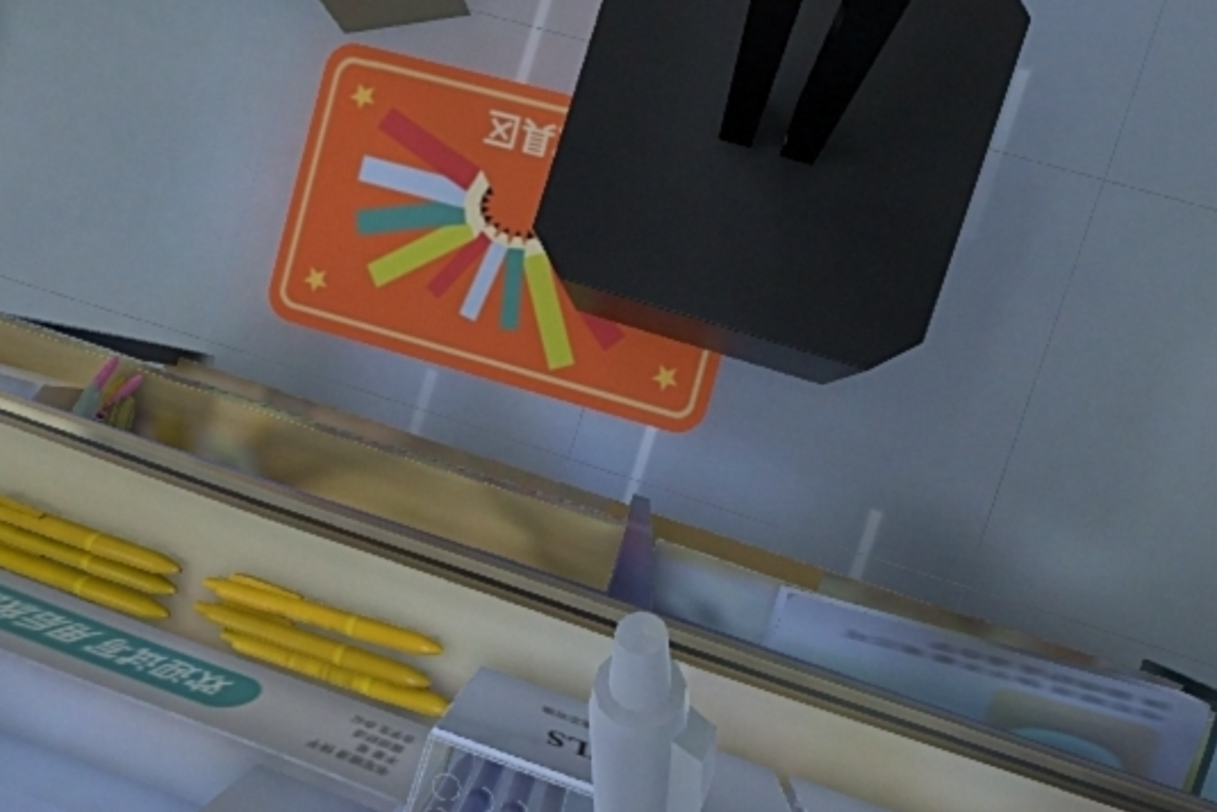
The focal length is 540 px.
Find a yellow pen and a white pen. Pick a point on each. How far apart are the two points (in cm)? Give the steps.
Yellow pen: at (406, 638), depth ≈ 29.2 cm
White pen: at (665, 747), depth ≈ 6.1 cm
Offset in the image plane ≈ 13.7 cm
Depth offset = 29.2 − 6.1 = 23.1 cm
Straight-line distance = √(offset in the image plane² + depth offset²) = √(13.7² + 23.1²) = 26.9 cm
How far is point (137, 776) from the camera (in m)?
0.261
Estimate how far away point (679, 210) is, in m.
0.801
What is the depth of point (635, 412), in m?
1.056
